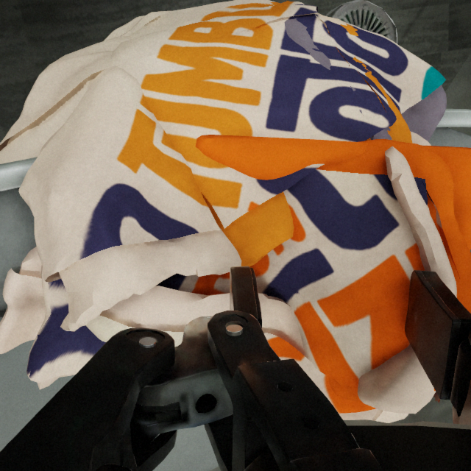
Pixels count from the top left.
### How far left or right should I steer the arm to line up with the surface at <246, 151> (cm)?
Left 2.4 centimetres

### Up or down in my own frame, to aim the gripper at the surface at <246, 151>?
Up

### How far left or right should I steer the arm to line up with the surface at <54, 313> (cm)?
Left 8.8 centimetres

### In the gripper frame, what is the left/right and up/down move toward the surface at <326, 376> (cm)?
Right 0.5 centimetres, down 4.0 centimetres

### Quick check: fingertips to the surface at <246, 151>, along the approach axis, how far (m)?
0.025 metres

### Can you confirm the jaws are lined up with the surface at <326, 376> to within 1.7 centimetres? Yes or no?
No

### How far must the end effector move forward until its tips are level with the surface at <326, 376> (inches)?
0.7 inches

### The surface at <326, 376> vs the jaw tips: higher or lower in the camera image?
Lower

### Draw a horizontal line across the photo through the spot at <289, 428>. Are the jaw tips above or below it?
Above

